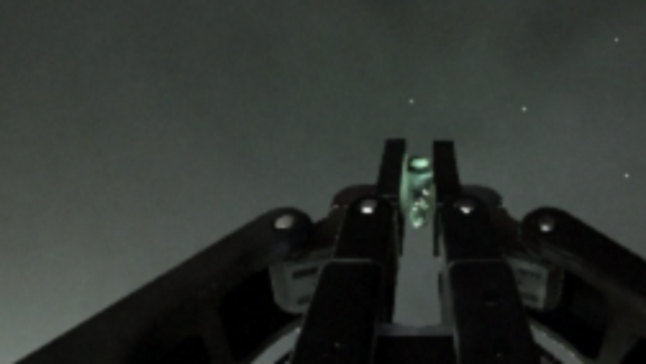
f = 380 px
(1) I'd like the distance from the camera to the spot at pixel (372, 32). Reply in plain English.
Solution: Approximately 17.0 cm.
(2) From where the camera sits, does the spot at pixel (144, 3) lie nearer than the spot at pixel (267, 244)? True or false?
Solution: false
(3) I'd like to know the distance between the spot at pixel (267, 244) and the spot at pixel (472, 175). Reply in plain English.
Solution: They're about 14.5 cm apart.
(4) the depth at the spot at pixel (472, 175)? Reply in plain English.
Solution: Roughly 19.9 cm from the viewpoint.
(5) is the spot at pixel (14, 37) nearer to camera compared to the spot at pixel (11, 229)
True or false?
Solution: true
(6) Estimate the real-world distance between the spot at pixel (14, 37) and the spot at pixel (137, 121). Reply in plain English.
Solution: approx 6.3 cm
(7) What is the Euclidean distance between the spot at pixel (372, 32) and the spot at pixel (11, 229)? Reply in plain English.
Solution: Just about 25.0 cm.
(8) Taking 35 cm as the threshold, is the spot at pixel (137, 121) beyond it from the camera? True or false?
Solution: false
